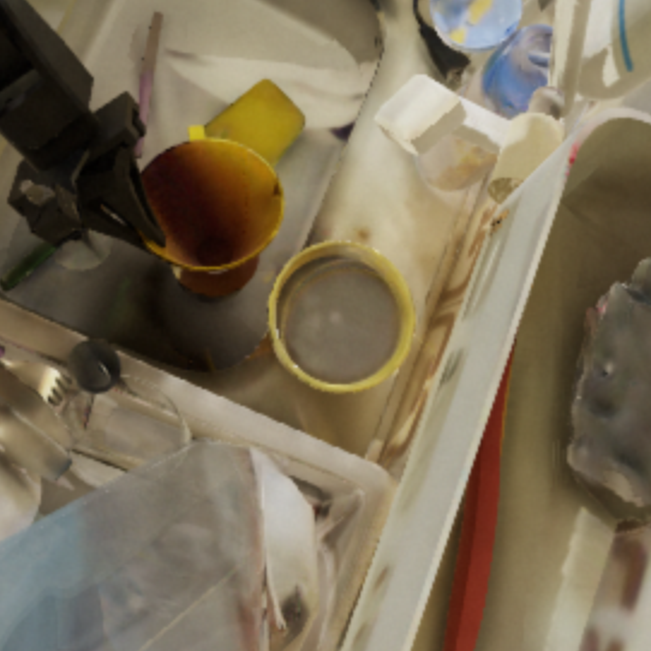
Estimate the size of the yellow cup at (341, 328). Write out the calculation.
Actual size ≈ 11.8 cm
Endpoints: (341, 240), (341, 393)
Apparent size = 393 - 240 = 153 px
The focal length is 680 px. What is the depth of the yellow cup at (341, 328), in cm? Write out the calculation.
Distance = focal length * actual size / apparent size = 680 * 11.8 / 153 = 52.4 cm
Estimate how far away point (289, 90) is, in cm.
74.1
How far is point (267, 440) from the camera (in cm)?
47.4
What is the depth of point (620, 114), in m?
0.23
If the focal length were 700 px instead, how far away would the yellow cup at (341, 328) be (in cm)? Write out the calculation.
Distance = focal length * actual size / apparent size = 700 * 11.8 / 153 = 54.0 cm
